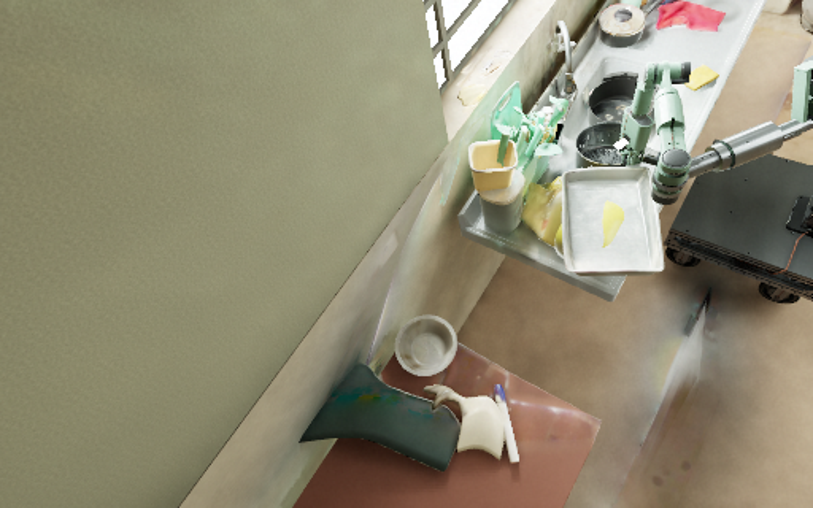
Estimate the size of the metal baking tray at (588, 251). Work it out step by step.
True size ≈ 26.6 cm
Edge pixels: (562, 221), (658, 221)
Size in pixels = 658 − 562 = 96 px
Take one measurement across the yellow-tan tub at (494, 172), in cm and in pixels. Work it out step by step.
True size ≈ 14.2 cm
Edge pixels: (490, 141), (496, 188)
Size in pixels = √((496 − 490)² + (188 − 141)²) = 47 px
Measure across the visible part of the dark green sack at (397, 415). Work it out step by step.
True size ≈ 40.9 cm
Edge pixels: (326, 401), (460, 429)
Size in pixels = √((460 − 326)² + (429 − 401)²) = 137 px
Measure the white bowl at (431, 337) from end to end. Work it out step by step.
True size ≈ 19.9 cm
Edge pixels: (403, 368), (447, 324)
Size in pixels = √((447 − 403)² + (368 − 324)²) = 62 px
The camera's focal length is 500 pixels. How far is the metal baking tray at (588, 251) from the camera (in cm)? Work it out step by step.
Distance = focal length × true size / size in pixels = 500 × 26.6 / 96 = 138.5 cm
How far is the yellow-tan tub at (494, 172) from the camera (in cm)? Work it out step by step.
Distance = focal length × true size / size in pixels = 500 × 14.2 / 47 = 151.1 cm
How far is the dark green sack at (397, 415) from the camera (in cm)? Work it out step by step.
Distance = focal length × true size / size in pixels = 500 × 40.9 / 137 = 149.3 cm
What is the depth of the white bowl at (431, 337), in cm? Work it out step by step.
Distance = focal length × true size / size in pixels = 500 × 19.9 / 62 = 160.5 cm
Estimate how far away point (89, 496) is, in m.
0.889
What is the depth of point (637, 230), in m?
1.468
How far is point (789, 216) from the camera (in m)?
1.979
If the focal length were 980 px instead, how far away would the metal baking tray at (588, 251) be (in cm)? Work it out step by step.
Distance = focal length × true size / size in pixels = 980 × 26.6 / 96 = 271.5 cm
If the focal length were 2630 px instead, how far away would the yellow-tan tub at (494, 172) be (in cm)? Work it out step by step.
Distance = focal length × true size / size in pixels = 2630 × 14.2 / 47 = 794.6 cm
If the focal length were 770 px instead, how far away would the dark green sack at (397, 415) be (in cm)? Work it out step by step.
Distance = focal length × true size / size in pixels = 770 × 40.9 / 137 = 229.9 cm
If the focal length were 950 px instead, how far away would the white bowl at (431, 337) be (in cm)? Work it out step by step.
Distance = focal length × true size / size in pixels = 950 × 19.9 / 62 = 304.9 cm
